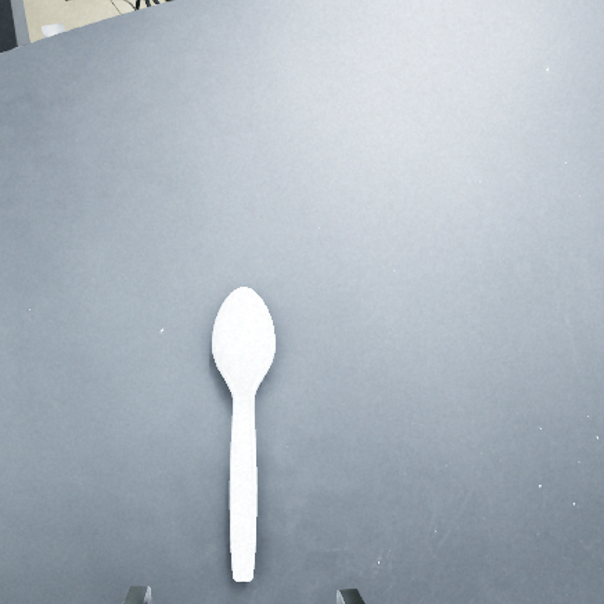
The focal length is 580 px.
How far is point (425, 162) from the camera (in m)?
0.316
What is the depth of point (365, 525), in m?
0.260
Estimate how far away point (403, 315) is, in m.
0.290
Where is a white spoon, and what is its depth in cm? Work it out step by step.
Pixel: (245, 323)
Opposite edges: (243, 286), (243, 580)
Apparent size = 580 - 286 = 294 px
Physical size ~ 14.4 cm
Distance = focal length * physical size / apparent size = 580 * 14.4 / 294 = 28.4 cm
